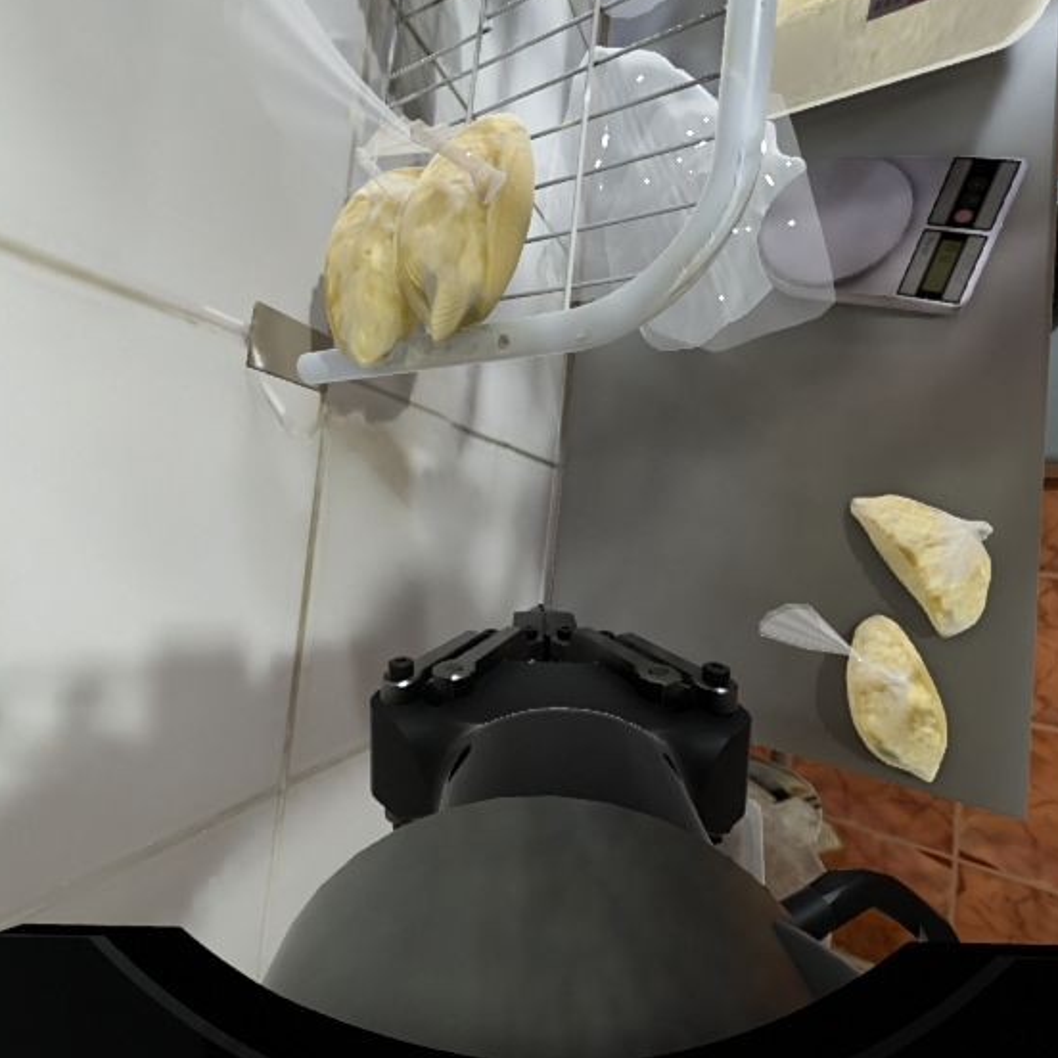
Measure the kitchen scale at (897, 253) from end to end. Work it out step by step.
Real size ≈ 17.1 cm
Opposite edges: (917, 155), (917, 310)
Apparent size = 310 − 155 = 155 px
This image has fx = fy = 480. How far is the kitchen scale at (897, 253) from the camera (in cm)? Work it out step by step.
Depth = focal length × real size ÷ apparent size = 480 × 17.1 ÷ 155 = 53.0 cm
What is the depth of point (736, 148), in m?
0.220
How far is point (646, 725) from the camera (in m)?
0.110
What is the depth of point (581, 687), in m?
0.128
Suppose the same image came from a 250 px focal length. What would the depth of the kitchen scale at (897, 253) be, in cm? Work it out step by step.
Depth = focal length × real size ÷ apparent size = 250 × 17.1 ÷ 155 = 27.6 cm
